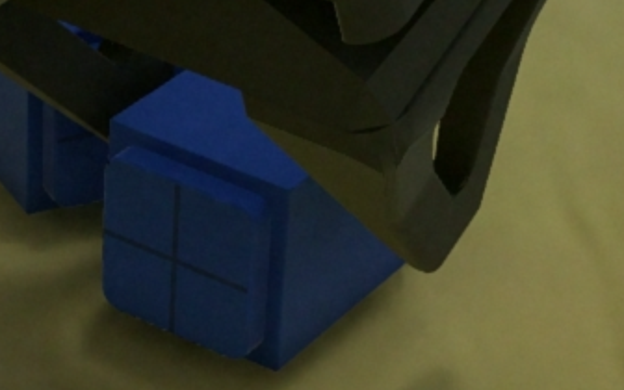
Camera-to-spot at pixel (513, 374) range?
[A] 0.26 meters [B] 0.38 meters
[B]
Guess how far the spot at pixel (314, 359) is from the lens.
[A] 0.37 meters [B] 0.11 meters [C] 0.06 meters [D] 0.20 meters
[A]
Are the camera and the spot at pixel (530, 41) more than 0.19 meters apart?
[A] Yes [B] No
[A]
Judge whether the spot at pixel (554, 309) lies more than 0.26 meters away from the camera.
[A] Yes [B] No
[A]
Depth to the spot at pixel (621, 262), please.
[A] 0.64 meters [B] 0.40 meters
[B]
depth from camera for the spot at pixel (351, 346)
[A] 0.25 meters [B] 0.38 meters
[B]
